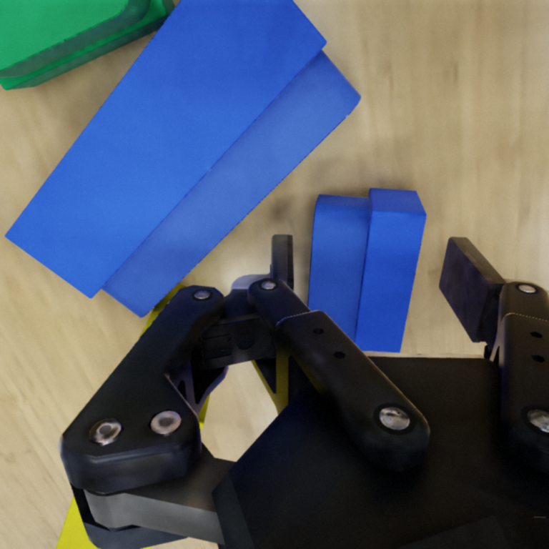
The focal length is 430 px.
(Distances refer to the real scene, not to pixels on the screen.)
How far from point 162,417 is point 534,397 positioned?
0.07m

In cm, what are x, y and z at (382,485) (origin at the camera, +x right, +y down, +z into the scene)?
(1.7, 3.4, 6.8)

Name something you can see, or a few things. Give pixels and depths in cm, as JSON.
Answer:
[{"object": "big blue block", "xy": [204, 144], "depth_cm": 14.1}]

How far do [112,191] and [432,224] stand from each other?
131 mm

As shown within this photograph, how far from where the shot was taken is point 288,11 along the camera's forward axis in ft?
0.41

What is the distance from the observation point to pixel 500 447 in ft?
0.24

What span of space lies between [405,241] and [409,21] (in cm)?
7.8

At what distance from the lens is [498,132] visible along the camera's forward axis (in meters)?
0.17

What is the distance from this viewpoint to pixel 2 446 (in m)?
0.25

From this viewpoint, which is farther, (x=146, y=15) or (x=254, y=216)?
(x=254, y=216)

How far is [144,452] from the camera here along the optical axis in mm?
71

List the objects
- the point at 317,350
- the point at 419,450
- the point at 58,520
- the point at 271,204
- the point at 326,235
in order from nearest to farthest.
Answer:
the point at 419,450 < the point at 317,350 < the point at 326,235 < the point at 271,204 < the point at 58,520

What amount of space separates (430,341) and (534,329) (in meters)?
0.12

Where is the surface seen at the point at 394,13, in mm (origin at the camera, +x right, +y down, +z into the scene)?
(43, -92, 150)

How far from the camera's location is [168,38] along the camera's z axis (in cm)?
12.7

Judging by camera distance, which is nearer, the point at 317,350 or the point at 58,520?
the point at 317,350

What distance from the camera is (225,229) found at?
15.6 cm

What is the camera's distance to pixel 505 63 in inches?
6.18
